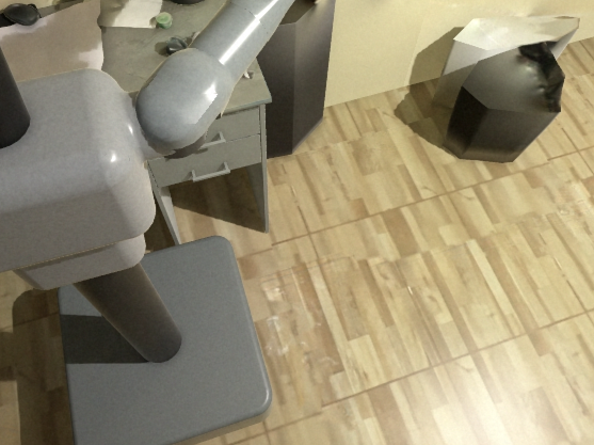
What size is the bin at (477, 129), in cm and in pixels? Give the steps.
Actual size: about 53.5 cm
Edges: (453, 153), (552, 54)
Apparent size = sqrt((552 - 453)^2 + (153 - 54)^2) = 140 px
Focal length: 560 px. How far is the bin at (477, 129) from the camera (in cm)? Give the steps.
Distance = focal length * actual size / apparent size = 560 * 53.5 / 140 = 214.0 cm
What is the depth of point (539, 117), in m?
2.03
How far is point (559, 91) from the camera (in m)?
2.06
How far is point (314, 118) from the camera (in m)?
2.32
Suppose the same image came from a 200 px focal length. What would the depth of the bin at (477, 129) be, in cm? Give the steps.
Distance = focal length * actual size / apparent size = 200 * 53.5 / 140 = 76.4 cm
